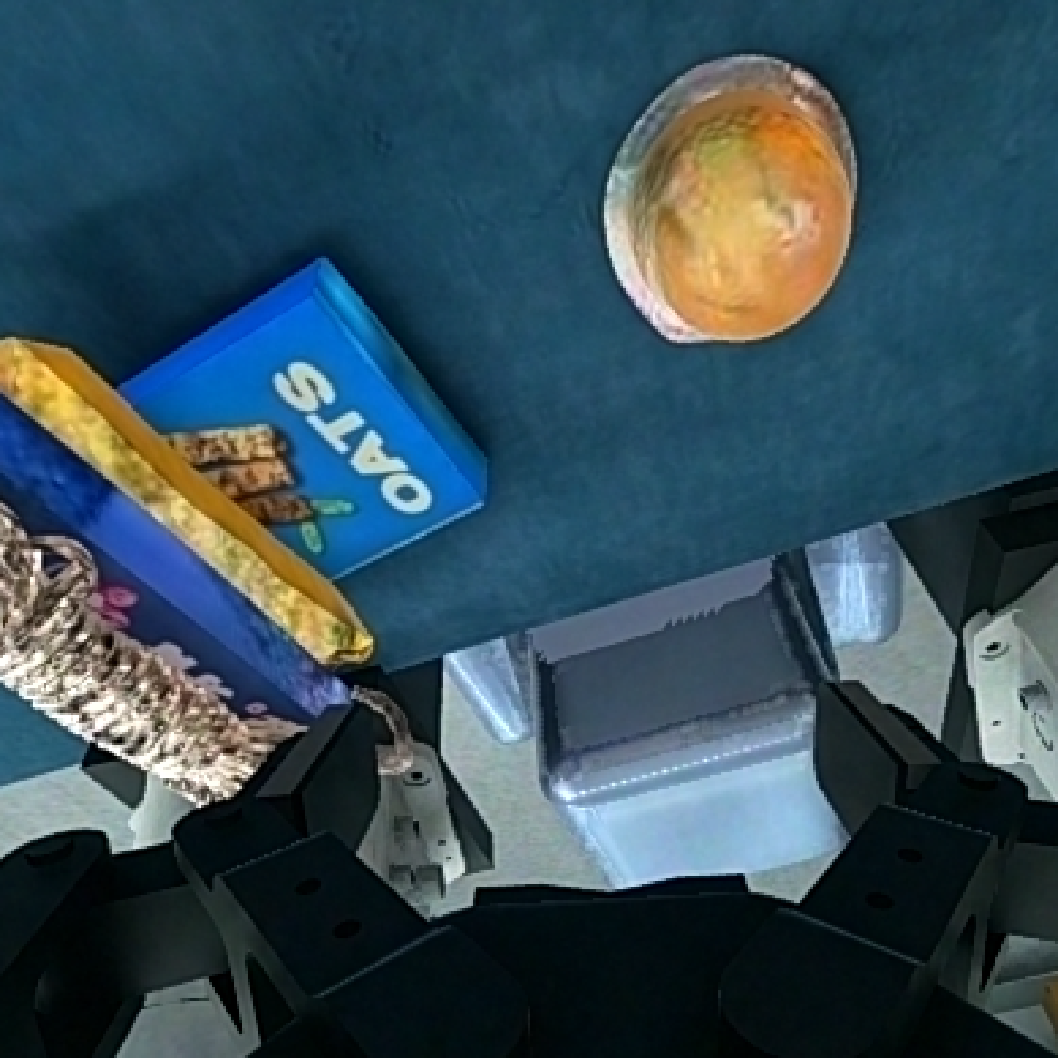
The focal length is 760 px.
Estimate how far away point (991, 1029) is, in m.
0.065
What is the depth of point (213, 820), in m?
0.097
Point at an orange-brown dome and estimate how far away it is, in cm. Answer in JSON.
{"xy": [771, 189], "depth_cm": 22.9}
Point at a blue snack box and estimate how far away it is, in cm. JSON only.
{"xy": [319, 373], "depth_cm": 26.3}
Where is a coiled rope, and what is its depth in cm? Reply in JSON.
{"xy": [6, 613], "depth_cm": 20.2}
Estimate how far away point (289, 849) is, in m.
0.084
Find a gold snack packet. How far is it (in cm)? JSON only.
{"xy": [140, 471], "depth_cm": 25.3}
